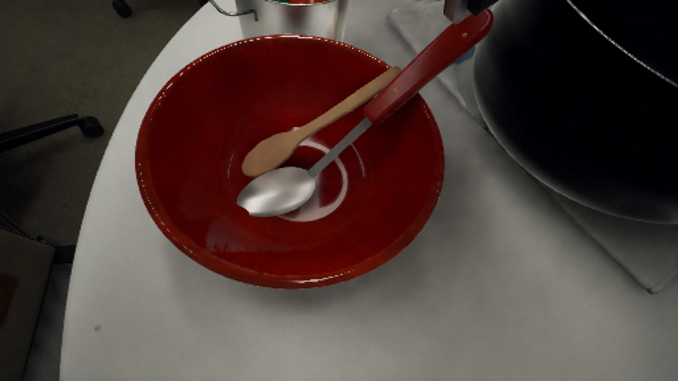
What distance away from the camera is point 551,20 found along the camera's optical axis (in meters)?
0.16

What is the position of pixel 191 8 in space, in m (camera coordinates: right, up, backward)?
(-0.689, 0.850, -1.307)

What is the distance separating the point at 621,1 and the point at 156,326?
475mm

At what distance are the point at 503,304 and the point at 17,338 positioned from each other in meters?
0.47

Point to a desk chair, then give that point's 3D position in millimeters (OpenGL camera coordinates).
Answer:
(53,125), at (-865, 199, -849)

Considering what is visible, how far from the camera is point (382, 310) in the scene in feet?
0.56

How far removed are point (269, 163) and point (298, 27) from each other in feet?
0.33

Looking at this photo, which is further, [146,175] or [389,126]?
[389,126]

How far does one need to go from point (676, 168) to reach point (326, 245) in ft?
0.64

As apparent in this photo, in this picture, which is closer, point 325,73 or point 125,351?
point 125,351

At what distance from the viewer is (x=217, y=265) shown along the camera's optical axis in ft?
0.38

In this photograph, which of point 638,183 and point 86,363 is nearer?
point 86,363

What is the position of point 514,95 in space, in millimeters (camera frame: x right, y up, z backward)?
(119, 64, -190)

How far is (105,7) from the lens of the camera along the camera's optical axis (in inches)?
48.72

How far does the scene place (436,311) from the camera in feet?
0.57

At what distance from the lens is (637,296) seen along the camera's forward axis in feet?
0.64

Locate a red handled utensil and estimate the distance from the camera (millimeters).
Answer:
(420, 70), 166 millimeters

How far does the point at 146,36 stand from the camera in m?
1.19

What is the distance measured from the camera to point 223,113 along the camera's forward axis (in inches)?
7.39

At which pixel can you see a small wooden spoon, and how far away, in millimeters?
(282, 148), 190 millimeters
